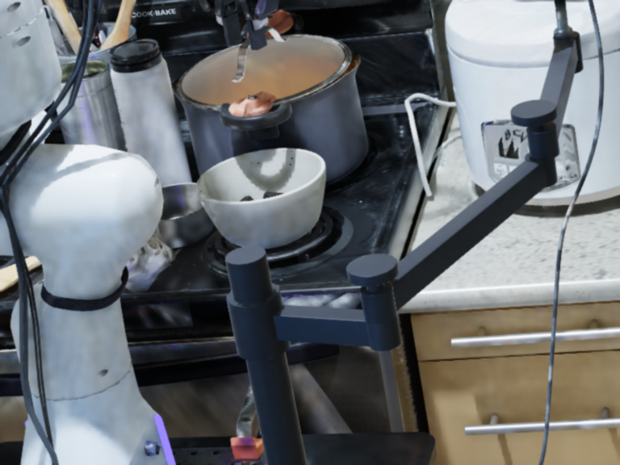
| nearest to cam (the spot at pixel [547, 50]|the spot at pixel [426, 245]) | the spot at pixel [426, 245] |
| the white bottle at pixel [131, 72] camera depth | 8 ft |
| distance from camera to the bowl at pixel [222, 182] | 8 ft |
